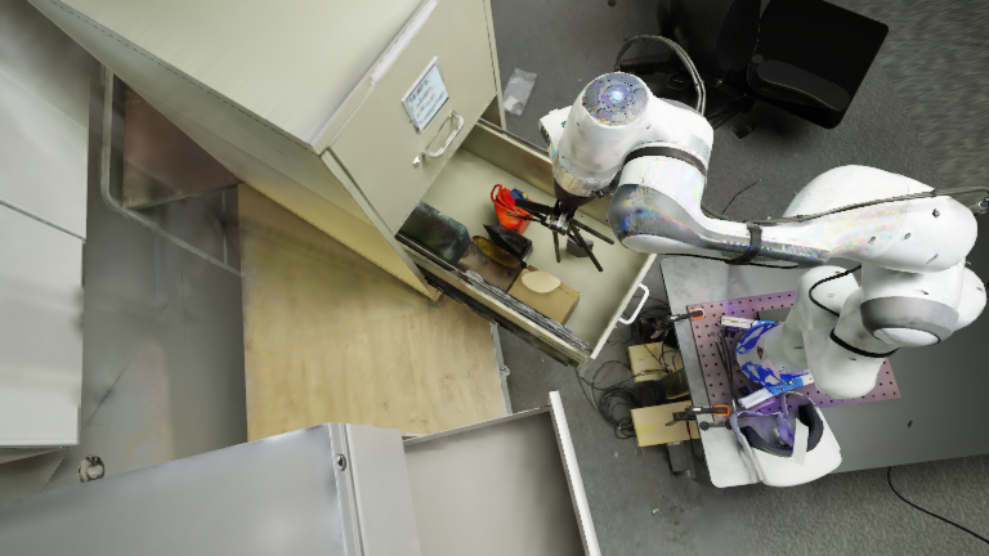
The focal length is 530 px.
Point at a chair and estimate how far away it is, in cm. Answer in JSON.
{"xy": [813, 53], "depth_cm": 197.3}
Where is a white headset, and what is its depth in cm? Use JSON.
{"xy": [784, 463], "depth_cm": 121.8}
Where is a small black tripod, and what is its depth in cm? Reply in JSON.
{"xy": [576, 232], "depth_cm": 95.6}
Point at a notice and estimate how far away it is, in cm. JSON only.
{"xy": [425, 108], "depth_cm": 82.1}
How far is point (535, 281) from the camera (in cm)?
109.3
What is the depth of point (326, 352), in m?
1.373
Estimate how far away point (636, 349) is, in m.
2.071
